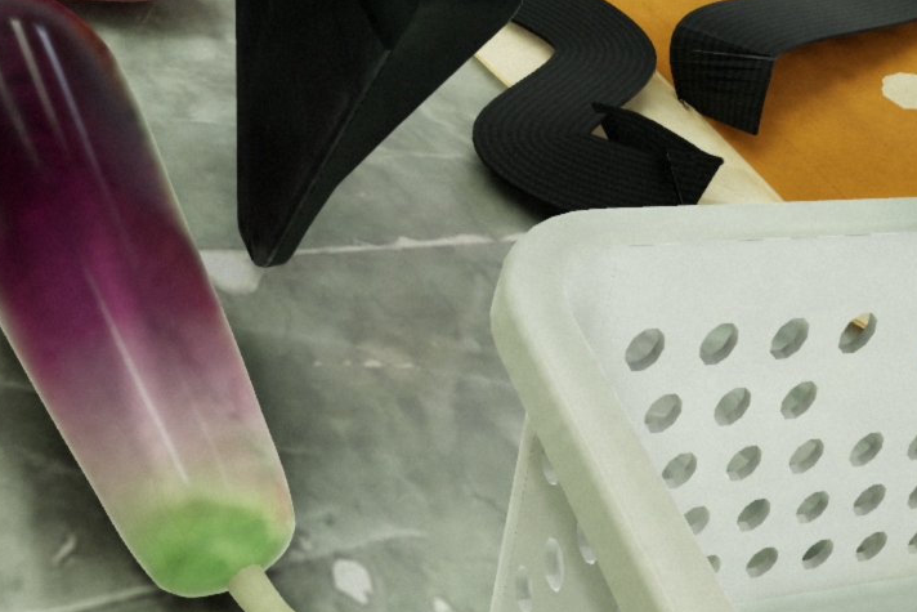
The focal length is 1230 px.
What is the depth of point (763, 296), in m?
0.163
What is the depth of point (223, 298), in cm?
25.2
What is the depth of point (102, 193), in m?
0.217
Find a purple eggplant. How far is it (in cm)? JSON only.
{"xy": [62, 231], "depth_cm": 21.0}
